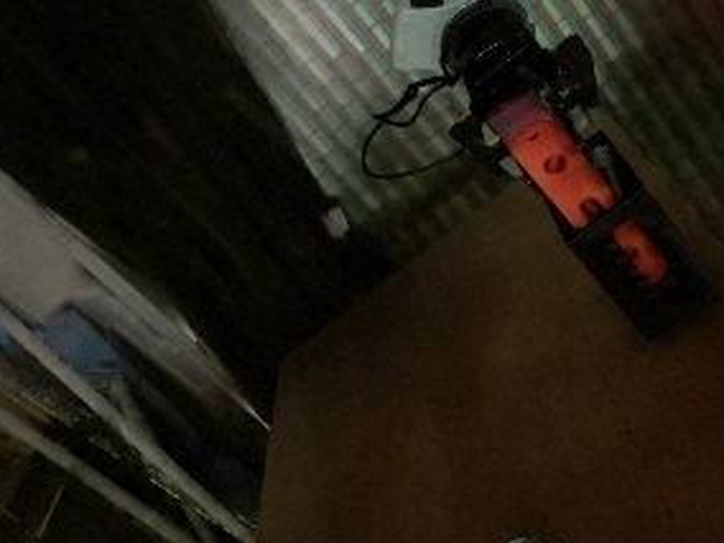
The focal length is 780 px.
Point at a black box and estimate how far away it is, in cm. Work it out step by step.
Location: (692, 296)
Opposite edges: (586, 267), (662, 210)
Span in pixels = sqrt((662 - 586)^2 + (267 - 210)^2) = 95 px
Actual span: about 7.7 cm
Depth = focal length * actual span / span in pixels = 780 * 7.7 / 95 = 63.2 cm
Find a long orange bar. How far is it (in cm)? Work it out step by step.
Location: (574, 189)
Opposite edges: (530, 175), (573, 142)
Span in pixels = sqrt((573 - 530)^2 + (175 - 142)^2) = 54 px
Actual span: about 4.1 cm
Depth = focal length * actual span / span in pixels = 780 * 4.1 / 54 = 59.2 cm
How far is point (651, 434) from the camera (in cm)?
61.9
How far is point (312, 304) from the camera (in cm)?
133.2
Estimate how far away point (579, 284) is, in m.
0.822
